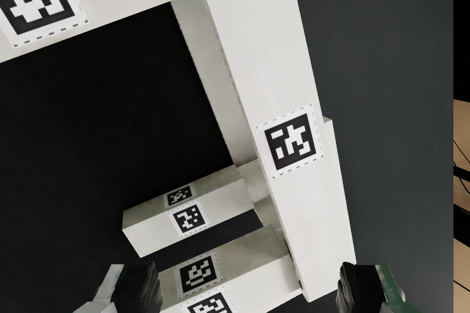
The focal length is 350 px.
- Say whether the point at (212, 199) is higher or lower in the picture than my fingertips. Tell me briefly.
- The point at (212, 199) is higher in the picture.
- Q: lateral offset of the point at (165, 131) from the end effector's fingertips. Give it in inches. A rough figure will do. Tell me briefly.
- About 3 in left, I think.
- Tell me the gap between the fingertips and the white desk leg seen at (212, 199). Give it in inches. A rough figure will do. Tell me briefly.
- Around 6 in, I'd say.
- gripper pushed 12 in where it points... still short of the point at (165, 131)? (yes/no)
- no
